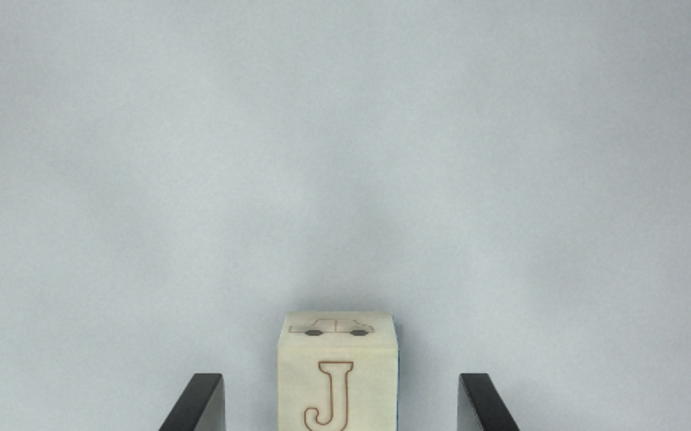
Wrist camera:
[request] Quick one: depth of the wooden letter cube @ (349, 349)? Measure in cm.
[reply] 16.4 cm.
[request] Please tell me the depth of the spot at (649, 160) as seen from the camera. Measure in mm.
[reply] 187 mm.
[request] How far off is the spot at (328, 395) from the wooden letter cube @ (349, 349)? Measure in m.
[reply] 0.013 m.
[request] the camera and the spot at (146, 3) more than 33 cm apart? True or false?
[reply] False.
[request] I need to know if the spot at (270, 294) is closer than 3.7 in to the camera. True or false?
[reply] False.
